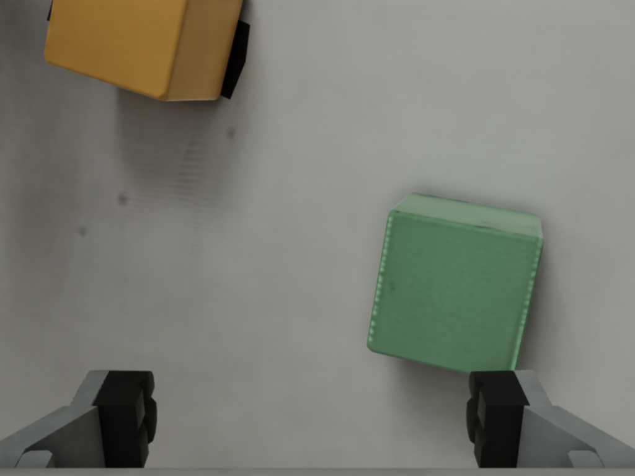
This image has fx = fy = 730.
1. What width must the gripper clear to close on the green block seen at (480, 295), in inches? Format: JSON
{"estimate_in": 1.8}
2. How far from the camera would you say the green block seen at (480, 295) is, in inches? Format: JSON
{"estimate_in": 8.8}
